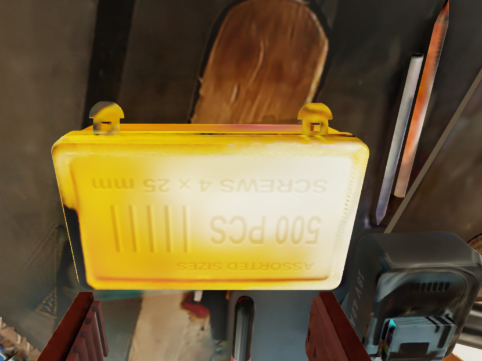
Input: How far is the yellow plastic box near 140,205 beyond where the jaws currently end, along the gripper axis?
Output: In the pointing direction, the distance still to close between the jaws and the yellow plastic box near 140,205 is 9.2 cm.
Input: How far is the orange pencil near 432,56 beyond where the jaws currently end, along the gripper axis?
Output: In the pointing direction, the distance still to close between the jaws and the orange pencil near 432,56 is 13.9 cm.
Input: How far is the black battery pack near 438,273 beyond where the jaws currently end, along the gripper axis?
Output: In the pointing direction, the distance still to close between the jaws and the black battery pack near 438,273 is 10.6 cm.
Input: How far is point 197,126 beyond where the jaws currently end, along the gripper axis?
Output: In the pointing direction, the distance still to close between the jaws and point 197,126 is 13.3 cm.
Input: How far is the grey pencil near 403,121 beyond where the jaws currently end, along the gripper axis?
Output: In the pointing direction, the distance still to close between the jaws and the grey pencil near 403,121 is 13.8 cm.
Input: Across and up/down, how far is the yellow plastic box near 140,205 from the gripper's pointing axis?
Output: To line the gripper up with the yellow plastic box near 140,205 in its own frame, it should move 4.0 cm to the left and 1.0 cm down.
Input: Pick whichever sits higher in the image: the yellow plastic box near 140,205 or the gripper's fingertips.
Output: The yellow plastic box near 140,205 is higher in the image.
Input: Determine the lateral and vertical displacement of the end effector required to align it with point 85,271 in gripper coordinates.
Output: The alignment correction needed for point 85,271 in the gripper frame is 8.0 cm to the left and 5.9 cm down.
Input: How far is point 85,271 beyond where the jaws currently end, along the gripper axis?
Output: In the pointing direction, the distance still to close between the jaws and point 85,271 is 9.2 cm.
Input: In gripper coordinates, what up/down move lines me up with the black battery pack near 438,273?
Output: The gripper's vertical error to the black battery pack near 438,273, expressed in its own frame, is 7.2 cm down.
